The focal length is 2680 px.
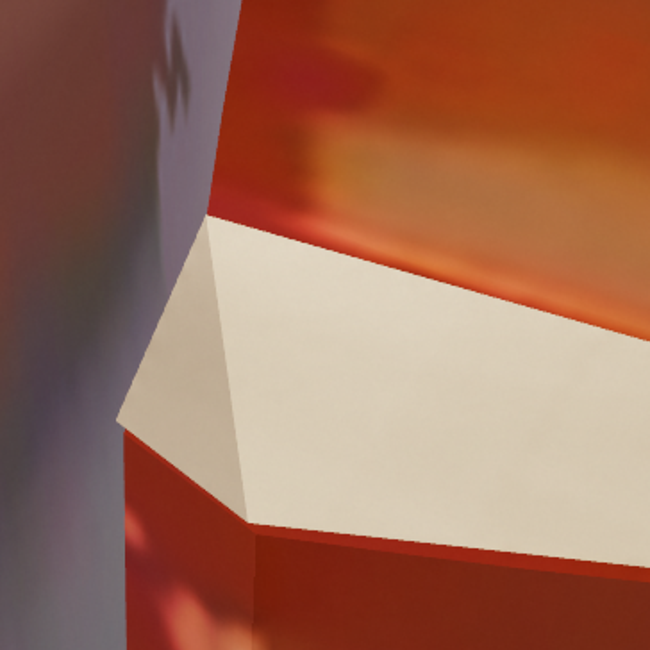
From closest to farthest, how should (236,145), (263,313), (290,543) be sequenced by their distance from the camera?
(290,543) < (263,313) < (236,145)

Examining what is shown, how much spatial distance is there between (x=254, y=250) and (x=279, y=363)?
2.1 centimetres

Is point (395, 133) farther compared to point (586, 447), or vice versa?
point (395, 133)

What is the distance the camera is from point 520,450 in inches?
12.77

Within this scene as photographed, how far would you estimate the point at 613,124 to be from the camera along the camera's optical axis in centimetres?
38.0

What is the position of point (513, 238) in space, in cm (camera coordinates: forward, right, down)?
(35.7, 2.5, -1.2)

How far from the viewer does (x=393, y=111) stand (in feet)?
1.24

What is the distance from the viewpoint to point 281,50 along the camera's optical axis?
38.9cm

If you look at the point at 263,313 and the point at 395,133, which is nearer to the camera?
the point at 263,313

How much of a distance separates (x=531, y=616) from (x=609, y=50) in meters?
0.11

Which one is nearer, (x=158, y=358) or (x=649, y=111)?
(x=158, y=358)

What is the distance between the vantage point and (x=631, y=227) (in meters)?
0.36

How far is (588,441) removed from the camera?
32.6 centimetres

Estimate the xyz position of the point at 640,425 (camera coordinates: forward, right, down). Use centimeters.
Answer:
(32.8, 3.9, 1.2)

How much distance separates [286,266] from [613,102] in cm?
6.5

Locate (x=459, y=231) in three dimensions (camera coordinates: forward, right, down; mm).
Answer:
(357, 18, -12)

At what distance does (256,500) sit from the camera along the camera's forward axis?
31.7cm

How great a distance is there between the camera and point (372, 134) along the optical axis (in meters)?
0.37

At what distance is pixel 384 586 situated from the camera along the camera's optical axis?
317 millimetres

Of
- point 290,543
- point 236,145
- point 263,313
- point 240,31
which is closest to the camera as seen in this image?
point 290,543

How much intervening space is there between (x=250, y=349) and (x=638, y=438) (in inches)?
1.95

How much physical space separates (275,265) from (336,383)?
0.02 m
